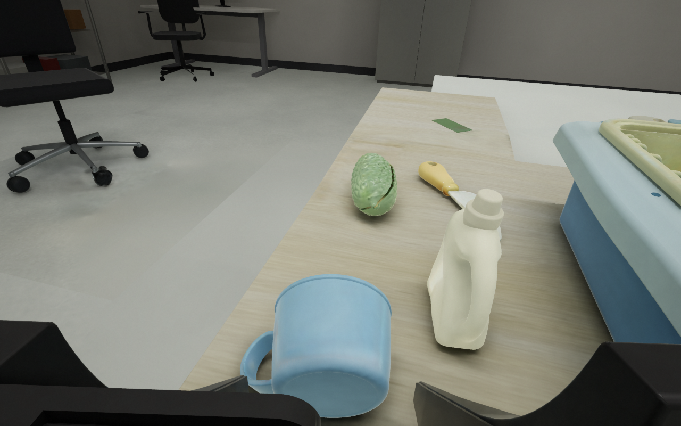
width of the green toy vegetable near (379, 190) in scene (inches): 1.6
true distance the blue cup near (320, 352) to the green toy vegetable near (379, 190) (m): 0.176
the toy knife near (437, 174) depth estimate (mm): 361
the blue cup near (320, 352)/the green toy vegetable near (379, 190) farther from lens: green toy vegetable
